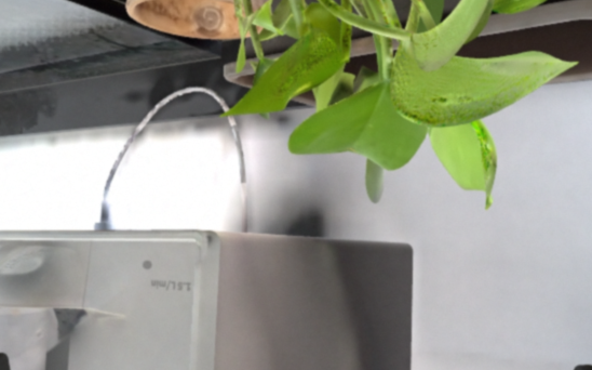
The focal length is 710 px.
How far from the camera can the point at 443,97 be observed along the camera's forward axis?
0.751 feet

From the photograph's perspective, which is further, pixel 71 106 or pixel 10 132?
pixel 10 132

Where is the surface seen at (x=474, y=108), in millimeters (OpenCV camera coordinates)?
(55, -23, 219)

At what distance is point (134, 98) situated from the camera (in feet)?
3.154

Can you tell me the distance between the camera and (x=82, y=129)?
1.027 m

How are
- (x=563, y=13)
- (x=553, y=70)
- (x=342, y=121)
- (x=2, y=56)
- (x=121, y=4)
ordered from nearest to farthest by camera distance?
(x=553, y=70)
(x=342, y=121)
(x=563, y=13)
(x=121, y=4)
(x=2, y=56)

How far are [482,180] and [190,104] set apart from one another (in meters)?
0.703

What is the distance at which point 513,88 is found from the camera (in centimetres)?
21.4

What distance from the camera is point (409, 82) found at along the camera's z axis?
0.238m

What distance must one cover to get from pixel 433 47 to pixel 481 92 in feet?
0.102

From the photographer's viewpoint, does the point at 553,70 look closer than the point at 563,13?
Yes

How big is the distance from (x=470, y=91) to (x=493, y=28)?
257mm

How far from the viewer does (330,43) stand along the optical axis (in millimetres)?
275

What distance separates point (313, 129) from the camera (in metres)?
0.266

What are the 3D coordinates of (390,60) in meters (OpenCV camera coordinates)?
(0.032, -0.043, 0.242)

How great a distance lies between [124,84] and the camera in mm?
975

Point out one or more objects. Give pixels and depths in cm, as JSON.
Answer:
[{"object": "thin curved cable", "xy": [165, 101], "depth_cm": 91.5}]

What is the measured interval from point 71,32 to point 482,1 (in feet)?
2.296
